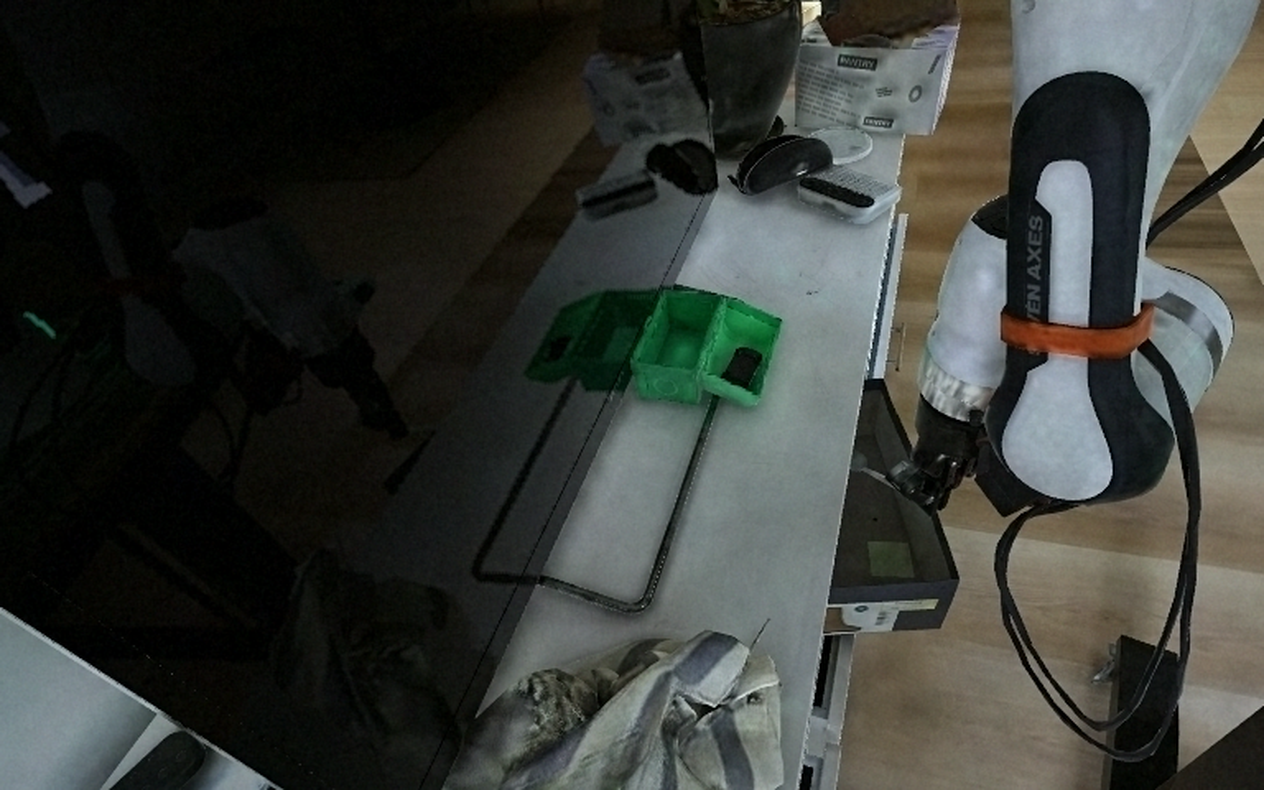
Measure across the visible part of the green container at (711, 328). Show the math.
True size ≈ 15.7 cm
Edge pixels: (640, 339), (771, 359)
Size in the image = sqrt((771 - 640)^2 + (359 - 339)^2) = 133 px
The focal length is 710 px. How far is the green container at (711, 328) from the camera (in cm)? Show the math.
Distance from the camera = focal length * true size / size in the image = 710 * 15.7 / 133 = 83.8 cm
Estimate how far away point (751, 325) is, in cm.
88.5
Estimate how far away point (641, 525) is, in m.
0.729
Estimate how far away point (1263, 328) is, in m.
1.576
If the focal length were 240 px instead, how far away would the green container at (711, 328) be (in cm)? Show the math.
Distance from the camera = focal length * true size / size in the image = 240 * 15.7 / 133 = 28.3 cm
